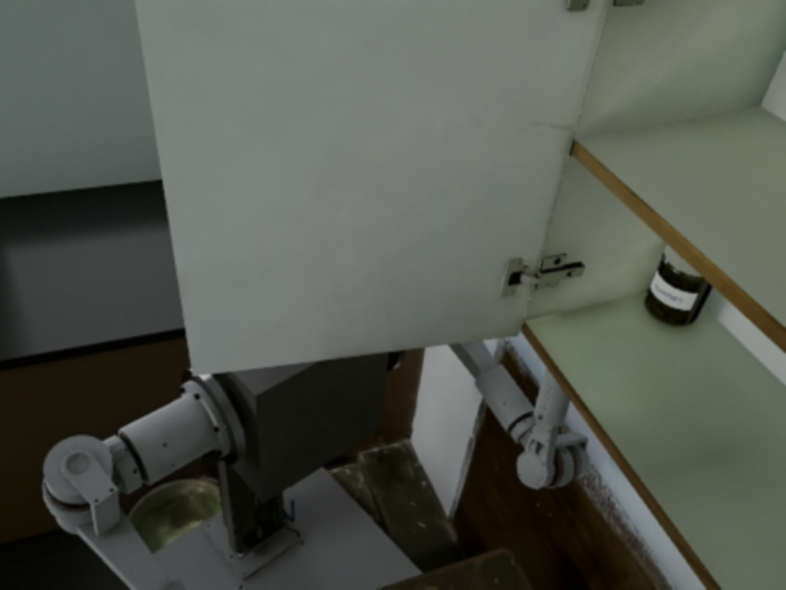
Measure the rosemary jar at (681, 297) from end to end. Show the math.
Real size ≈ 7.8 cm
Edges: (651, 282), (703, 308)
Apparent size = √((703 − 651)² + (308 − 282)²) = 58 px
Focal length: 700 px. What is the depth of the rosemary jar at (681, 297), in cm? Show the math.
Distance = focal length × real size / apparent size = 700 × 7.8 / 58 = 94.1 cm
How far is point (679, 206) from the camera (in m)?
0.701
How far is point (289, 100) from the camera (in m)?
0.683
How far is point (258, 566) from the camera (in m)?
1.748
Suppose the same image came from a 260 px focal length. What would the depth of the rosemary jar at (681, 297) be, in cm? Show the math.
Distance = focal length × real size / apparent size = 260 × 7.8 / 58 = 35.0 cm
